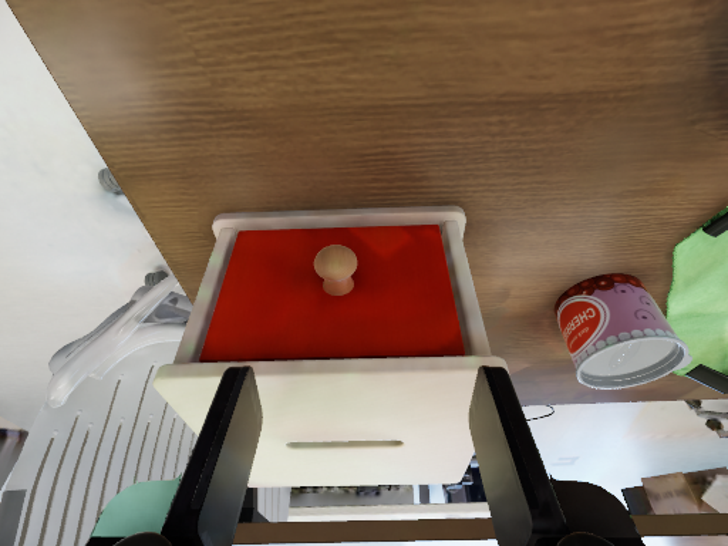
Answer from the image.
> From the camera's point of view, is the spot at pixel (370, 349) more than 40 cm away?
nope
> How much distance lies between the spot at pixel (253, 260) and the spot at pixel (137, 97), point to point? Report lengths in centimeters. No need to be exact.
Estimated: 9 cm.
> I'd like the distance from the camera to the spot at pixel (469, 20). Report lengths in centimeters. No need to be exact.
Looks like 16 cm.
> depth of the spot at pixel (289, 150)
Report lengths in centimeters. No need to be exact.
It's about 21 cm away.
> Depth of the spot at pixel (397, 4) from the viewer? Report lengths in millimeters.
About 159 mm.
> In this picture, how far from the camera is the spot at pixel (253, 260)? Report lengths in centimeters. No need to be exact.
The spot at pixel (253, 260) sits about 22 cm away.
